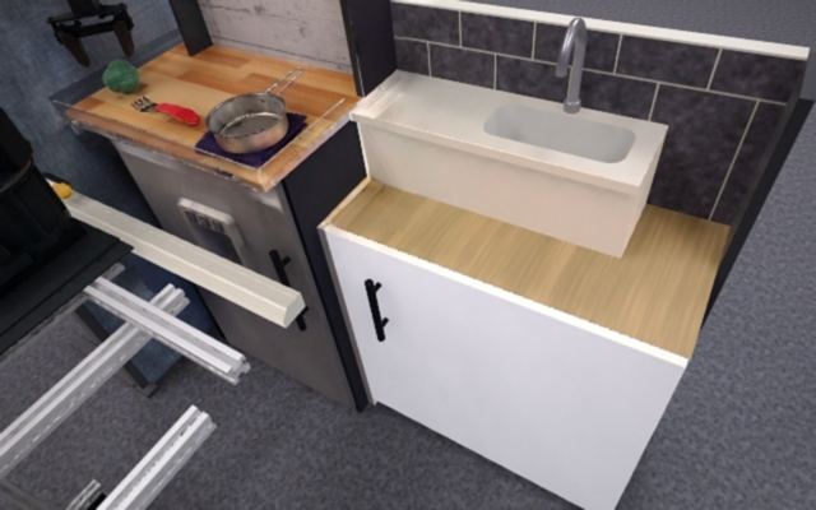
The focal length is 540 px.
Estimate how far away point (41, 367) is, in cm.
121.4
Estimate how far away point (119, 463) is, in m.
1.036
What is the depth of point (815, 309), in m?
1.126
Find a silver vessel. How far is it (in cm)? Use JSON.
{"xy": [249, 114], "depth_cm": 70.2}
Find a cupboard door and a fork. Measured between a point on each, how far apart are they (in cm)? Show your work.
Cupboard door: pixel (505, 375), depth ≈ 72.4 cm
Fork: pixel (181, 116), depth ≈ 70.7 cm
Offset across the image ≈ 55.0 cm
Depth offset = 72.4 - 70.7 = 1.7 cm
Total distance = √(offset across the image² + depth offset²) = √(55.0² + 1.7²) = 55.0 cm
